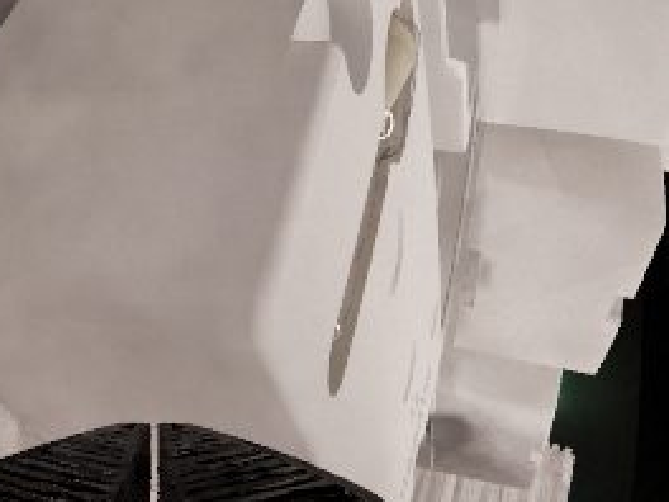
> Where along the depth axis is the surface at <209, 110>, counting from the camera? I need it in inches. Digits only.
5.6
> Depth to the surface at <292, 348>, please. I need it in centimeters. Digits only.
13.3
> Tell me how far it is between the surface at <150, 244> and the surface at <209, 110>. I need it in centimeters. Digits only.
3.3
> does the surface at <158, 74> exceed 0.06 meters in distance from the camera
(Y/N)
Y
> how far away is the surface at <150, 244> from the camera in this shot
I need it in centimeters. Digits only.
12.6
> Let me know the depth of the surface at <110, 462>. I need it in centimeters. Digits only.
9.1
